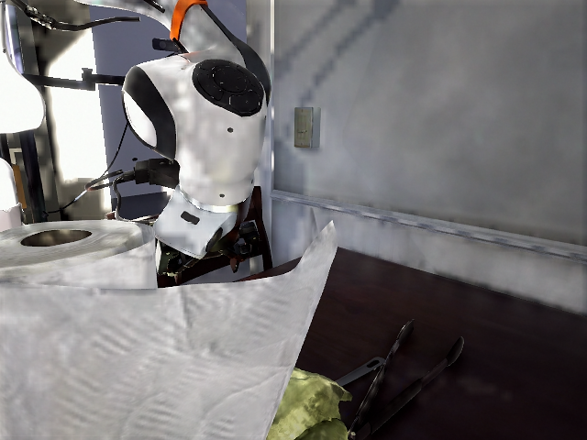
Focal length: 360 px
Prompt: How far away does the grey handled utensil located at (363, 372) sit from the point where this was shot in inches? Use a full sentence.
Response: The z-distance from the camera to the grey handled utensil located at (363, 372) is 21.9 inches.

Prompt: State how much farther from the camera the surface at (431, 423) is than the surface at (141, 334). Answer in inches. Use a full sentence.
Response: Depth-wise, the surface at (431, 423) exceeds the surface at (141, 334) by 10.4 inches.

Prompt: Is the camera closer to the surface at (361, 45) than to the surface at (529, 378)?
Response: No

